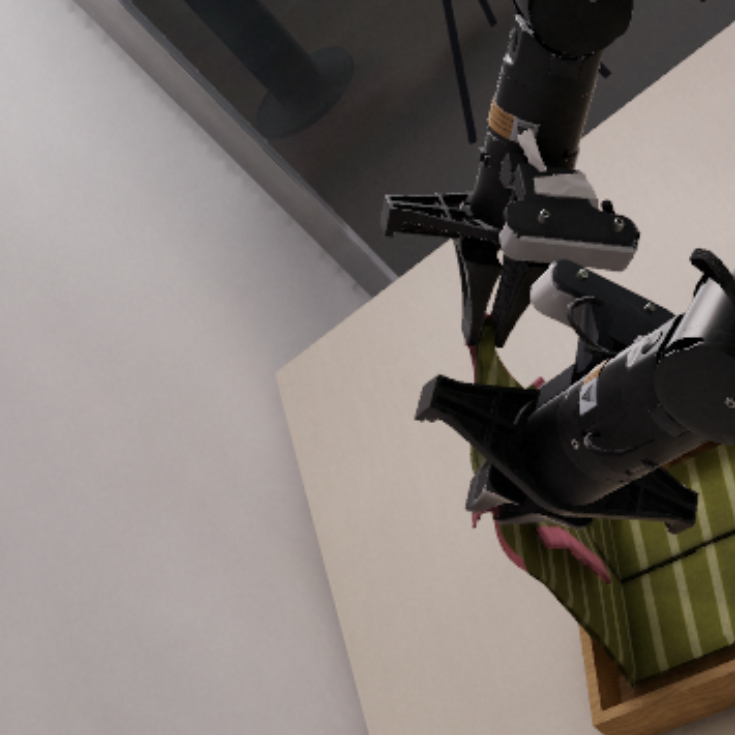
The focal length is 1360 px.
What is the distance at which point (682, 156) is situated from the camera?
1237mm

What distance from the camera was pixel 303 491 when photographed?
1292mm

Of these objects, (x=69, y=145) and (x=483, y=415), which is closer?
(x=483, y=415)

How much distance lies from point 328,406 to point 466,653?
36.3cm

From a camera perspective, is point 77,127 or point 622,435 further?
point 77,127

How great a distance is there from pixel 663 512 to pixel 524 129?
0.779 feet

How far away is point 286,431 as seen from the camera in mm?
1360

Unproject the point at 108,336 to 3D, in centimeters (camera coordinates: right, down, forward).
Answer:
(-21.2, -2.6, 114.0)

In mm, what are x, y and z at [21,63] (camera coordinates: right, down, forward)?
(-346, -306, 1392)

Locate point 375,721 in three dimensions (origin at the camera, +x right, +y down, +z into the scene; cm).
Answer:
(0.7, 27.5, 107.4)

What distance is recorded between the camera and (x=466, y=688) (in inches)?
40.79

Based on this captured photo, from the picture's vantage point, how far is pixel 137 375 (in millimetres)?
1139

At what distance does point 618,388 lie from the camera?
2.057 feet

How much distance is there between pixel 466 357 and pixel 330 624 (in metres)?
0.278

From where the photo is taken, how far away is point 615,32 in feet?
2.498

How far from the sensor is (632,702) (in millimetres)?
890

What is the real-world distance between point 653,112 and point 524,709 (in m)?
0.606

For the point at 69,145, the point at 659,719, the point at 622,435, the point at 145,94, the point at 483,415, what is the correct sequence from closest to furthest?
the point at 622,435
the point at 483,415
the point at 659,719
the point at 69,145
the point at 145,94

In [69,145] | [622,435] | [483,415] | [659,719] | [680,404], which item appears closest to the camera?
[680,404]

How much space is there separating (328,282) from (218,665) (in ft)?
3.297

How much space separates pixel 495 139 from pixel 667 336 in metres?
0.244

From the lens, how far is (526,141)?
0.784m
